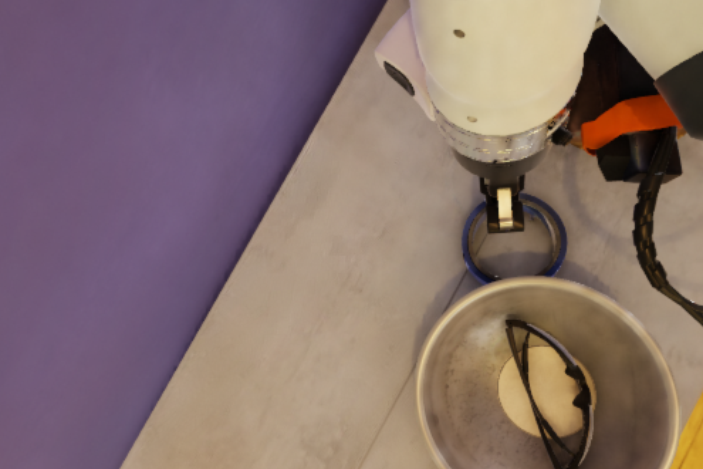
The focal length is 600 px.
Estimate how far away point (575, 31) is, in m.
0.27
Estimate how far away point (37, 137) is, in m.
0.38
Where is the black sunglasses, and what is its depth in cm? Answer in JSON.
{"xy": [578, 401], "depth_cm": 50.4}
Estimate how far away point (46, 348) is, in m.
0.47
